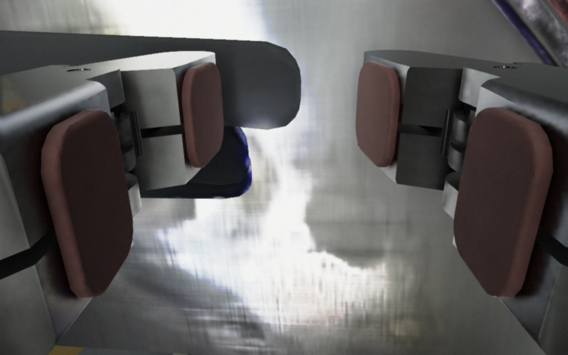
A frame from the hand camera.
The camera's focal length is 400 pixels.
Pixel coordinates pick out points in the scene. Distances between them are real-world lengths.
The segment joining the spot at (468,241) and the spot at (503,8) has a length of eleven centimetres.
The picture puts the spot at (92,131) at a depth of seven centimetres.
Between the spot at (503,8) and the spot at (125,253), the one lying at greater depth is the spot at (503,8).
